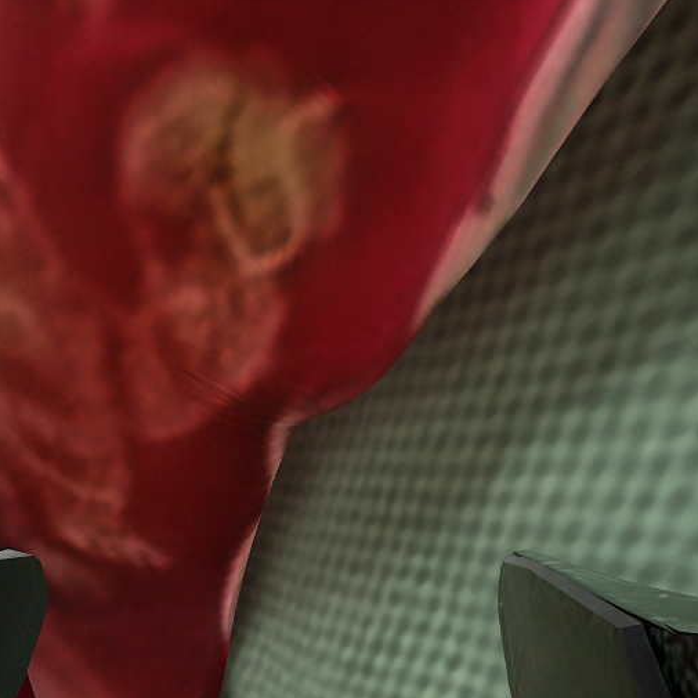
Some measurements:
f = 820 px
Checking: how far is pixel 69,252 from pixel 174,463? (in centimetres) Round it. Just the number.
6
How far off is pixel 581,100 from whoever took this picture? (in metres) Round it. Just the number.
0.11
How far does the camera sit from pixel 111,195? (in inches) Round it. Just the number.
6
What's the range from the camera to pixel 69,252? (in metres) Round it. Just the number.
0.17
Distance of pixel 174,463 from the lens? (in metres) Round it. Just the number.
0.20
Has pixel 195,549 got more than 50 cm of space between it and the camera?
Nope.
